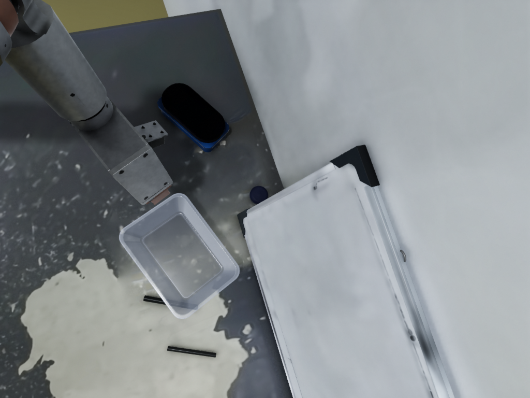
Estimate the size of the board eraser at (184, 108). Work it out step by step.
Physical size ≈ 12.4 cm
Edge pixels: (164, 90), (221, 140)
Size in pixels = √((221 − 164)² + (140 − 90)²) = 76 px
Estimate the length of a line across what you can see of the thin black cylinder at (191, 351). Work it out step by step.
Physical size ≈ 7.7 cm
Edge pixels: (167, 348), (216, 355)
Size in pixels = √((216 − 167)² + (355 − 348)²) = 49 px
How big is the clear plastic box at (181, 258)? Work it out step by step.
Physical size ≈ 16.3 cm
Edge pixels: (147, 212), (212, 298)
Size in pixels = √((212 − 147)² + (298 − 212)²) = 108 px
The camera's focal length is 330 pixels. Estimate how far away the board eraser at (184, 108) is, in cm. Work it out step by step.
Distance = focal length × physical size / size in pixels = 330 × 12.4 / 76 = 53.8 cm
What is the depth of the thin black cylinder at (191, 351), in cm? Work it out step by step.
Distance = focal length × physical size / size in pixels = 330 × 7.7 / 49 = 51.9 cm
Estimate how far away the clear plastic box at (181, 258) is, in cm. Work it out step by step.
Distance = focal length × physical size / size in pixels = 330 × 16.3 / 108 = 49.8 cm
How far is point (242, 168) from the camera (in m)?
0.595
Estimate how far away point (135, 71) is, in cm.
59.1
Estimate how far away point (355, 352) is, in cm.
37.6
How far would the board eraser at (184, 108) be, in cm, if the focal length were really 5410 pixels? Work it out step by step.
Distance = focal length × physical size / size in pixels = 5410 × 12.4 / 76 = 882.7 cm
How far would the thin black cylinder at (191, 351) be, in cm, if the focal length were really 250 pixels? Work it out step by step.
Distance = focal length × physical size / size in pixels = 250 × 7.7 / 49 = 39.3 cm
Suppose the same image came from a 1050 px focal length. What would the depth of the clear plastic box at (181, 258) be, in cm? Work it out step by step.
Distance = focal length × physical size / size in pixels = 1050 × 16.3 / 108 = 158.5 cm
